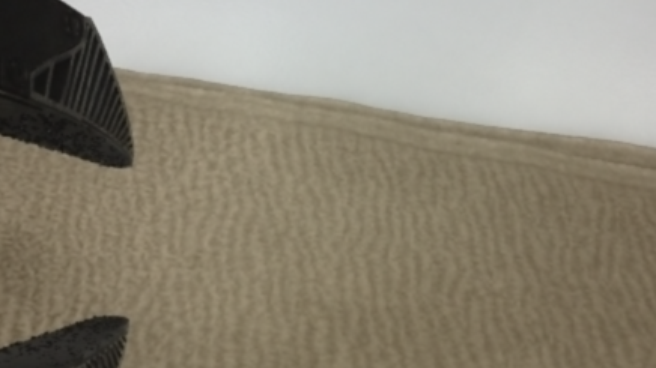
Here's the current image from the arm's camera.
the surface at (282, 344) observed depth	27.4 cm.
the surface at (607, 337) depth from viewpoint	27.8 cm.
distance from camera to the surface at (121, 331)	18.2 cm.
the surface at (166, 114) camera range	31.7 cm.
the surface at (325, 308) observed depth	28.1 cm.
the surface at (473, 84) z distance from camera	34.7 cm.
